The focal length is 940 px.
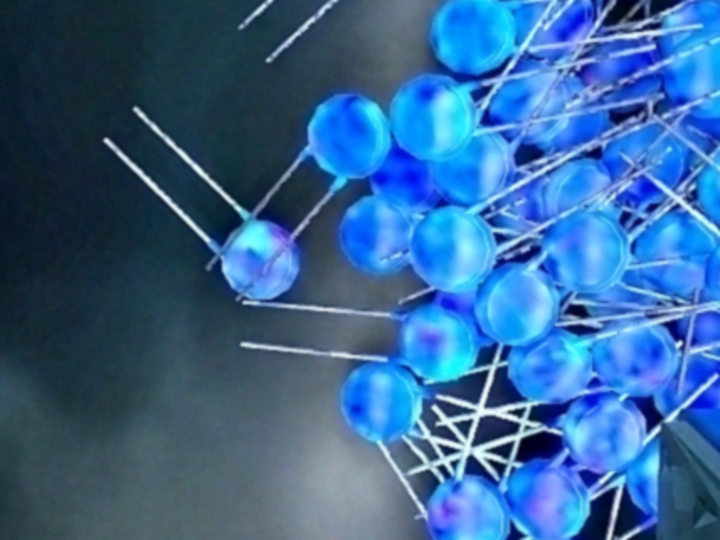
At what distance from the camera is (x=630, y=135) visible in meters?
0.143

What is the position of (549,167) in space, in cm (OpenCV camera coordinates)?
(2.8, -1.6, 14.0)

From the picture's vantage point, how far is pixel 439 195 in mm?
149

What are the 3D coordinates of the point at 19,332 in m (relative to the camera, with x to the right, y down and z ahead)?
(-0.058, 0.010, 0.161)

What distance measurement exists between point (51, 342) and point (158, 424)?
2.3 centimetres

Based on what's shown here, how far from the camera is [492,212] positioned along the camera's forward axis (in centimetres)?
14.7

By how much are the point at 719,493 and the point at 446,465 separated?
85 millimetres

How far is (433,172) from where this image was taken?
14.4cm

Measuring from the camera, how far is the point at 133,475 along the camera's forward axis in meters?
0.165

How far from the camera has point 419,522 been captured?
0.166m

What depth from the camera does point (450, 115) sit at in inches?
5.38

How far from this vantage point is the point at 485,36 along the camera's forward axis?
0.139 meters

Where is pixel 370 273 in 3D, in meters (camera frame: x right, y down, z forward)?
(0.002, 0.000, 0.158)

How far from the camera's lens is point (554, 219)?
0.141 meters

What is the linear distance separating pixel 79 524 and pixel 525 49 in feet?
0.357
